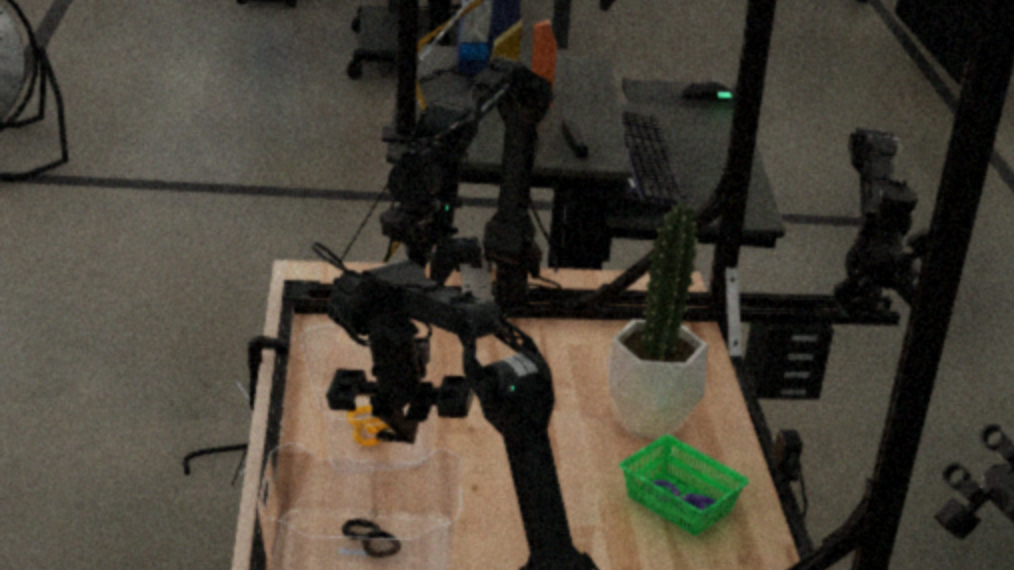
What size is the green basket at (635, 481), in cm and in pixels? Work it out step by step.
Physical size ≈ 16.1 cm
Edges: (632, 455), (728, 511)
Size in pixels = √((728 - 632)² + (511 - 455)²) = 111 px
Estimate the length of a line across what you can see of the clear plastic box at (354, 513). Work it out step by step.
Physical size ≈ 27.2 cm
Edges: (258, 509), (459, 518)
Size in pixels = √((459 - 258)² + (518 - 509)²) = 201 px
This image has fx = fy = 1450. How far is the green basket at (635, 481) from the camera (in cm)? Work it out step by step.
Depth = focal length · physical size / size in pixels = 1450 · 16.1 / 111 = 210.3 cm
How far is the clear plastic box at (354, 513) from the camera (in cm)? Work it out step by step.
Depth = focal length · physical size / size in pixels = 1450 · 27.2 / 201 = 196.2 cm
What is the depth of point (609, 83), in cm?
308.1
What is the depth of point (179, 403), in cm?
366.0
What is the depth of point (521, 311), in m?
2.495
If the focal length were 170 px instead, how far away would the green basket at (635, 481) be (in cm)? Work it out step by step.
Depth = focal length · physical size / size in pixels = 170 · 16.1 / 111 = 24.7 cm
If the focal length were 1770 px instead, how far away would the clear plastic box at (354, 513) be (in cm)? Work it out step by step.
Depth = focal length · physical size / size in pixels = 1770 · 27.2 / 201 = 239.5 cm
